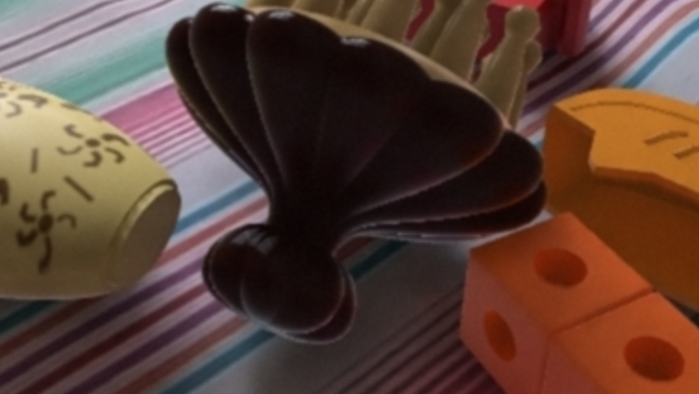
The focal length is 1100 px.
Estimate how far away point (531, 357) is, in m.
0.16
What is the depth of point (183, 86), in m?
0.18
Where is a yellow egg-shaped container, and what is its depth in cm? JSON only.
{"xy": [73, 221], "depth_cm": 17.3}
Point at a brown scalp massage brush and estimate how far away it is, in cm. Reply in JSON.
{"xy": [287, 115], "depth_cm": 16.1}
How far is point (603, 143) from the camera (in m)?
0.19
